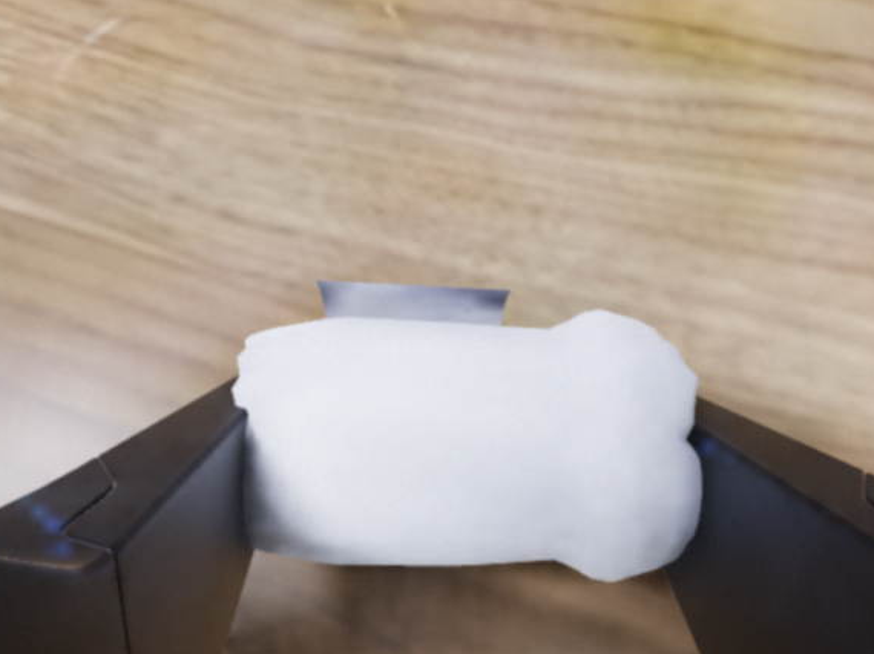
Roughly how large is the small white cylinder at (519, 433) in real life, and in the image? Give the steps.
Real size ≈ 5.1 cm
Edges: (248, 416), (689, 444)
Size in pixels = √((689 − 248)² + (444 − 416)²) = 442 px
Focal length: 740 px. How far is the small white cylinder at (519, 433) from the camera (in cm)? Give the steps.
Depth = focal length × real size / size in pixels = 740 × 5.1 / 442 = 8.5 cm
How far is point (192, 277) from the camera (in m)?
0.137
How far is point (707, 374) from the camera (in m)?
0.131
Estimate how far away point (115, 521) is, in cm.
6.1
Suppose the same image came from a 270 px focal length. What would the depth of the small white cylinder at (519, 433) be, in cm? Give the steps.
Depth = focal length × real size / size in pixels = 270 × 5.1 / 442 = 3.1 cm
